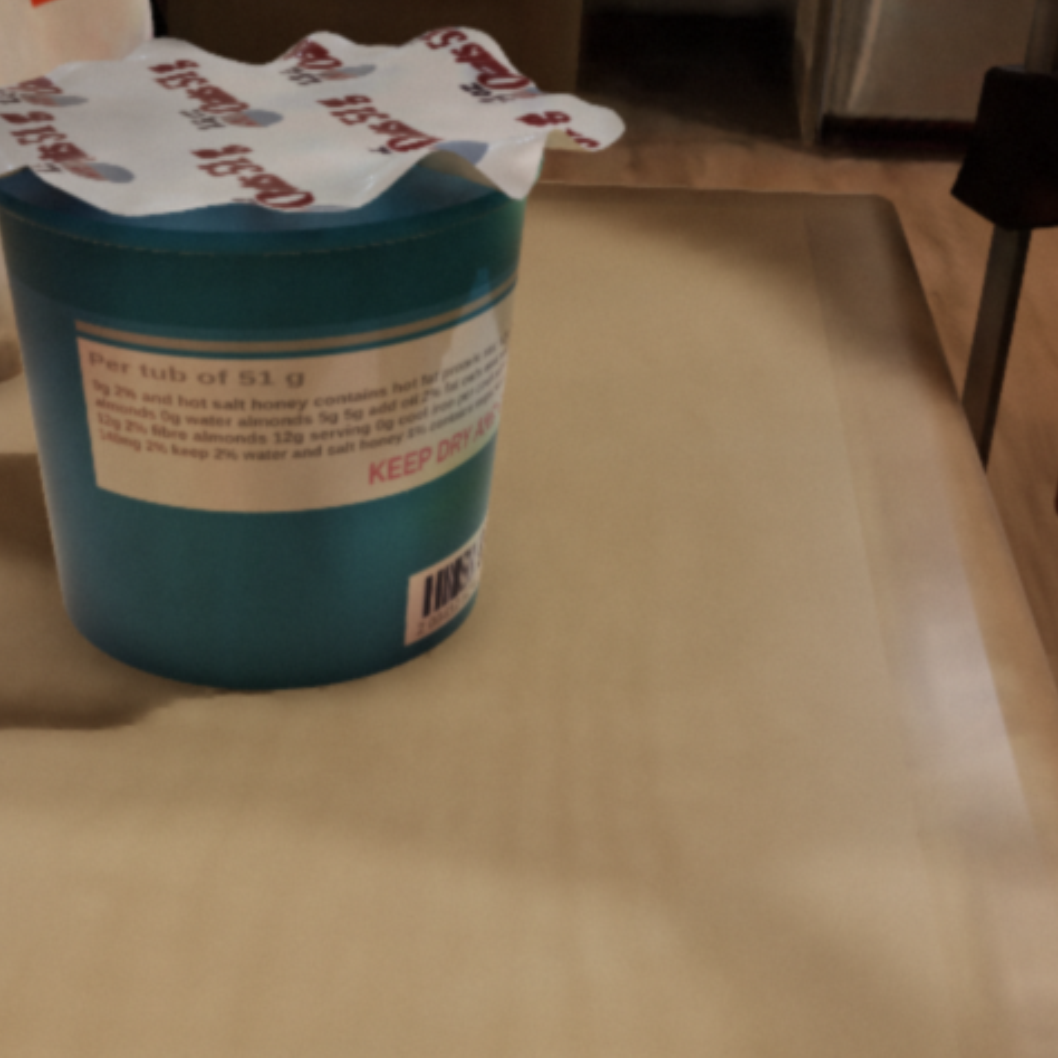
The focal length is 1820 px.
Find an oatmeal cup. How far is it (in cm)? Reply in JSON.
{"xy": [251, 416], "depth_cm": 26.2}
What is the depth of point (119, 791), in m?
0.265
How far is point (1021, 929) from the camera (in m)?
0.234
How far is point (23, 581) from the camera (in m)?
0.322
